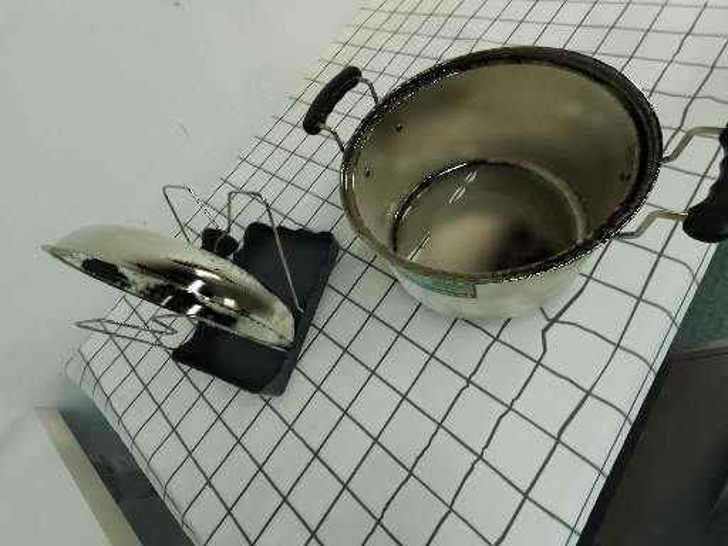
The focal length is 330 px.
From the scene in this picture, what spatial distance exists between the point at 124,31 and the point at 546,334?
57.0 cm

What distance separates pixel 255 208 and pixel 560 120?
0.40m

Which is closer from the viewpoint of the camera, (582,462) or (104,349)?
(582,462)

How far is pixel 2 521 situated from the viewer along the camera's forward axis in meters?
0.41

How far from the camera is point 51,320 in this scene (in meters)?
0.45

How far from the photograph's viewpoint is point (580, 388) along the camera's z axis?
0.899 feet

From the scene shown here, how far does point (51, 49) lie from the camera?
352 millimetres

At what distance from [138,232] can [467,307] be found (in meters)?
0.26

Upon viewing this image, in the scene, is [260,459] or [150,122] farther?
[150,122]

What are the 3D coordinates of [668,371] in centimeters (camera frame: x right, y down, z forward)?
(63.8, 20.7, 69.2)

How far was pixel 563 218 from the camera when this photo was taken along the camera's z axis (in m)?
0.34

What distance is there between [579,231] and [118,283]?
473 millimetres

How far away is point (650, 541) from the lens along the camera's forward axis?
457 millimetres

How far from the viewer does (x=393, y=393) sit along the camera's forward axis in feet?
1.05

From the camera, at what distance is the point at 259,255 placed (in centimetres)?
44.9

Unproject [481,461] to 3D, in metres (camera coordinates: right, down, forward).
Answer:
(0.097, 0.157, 0.275)

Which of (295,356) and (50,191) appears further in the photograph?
(50,191)
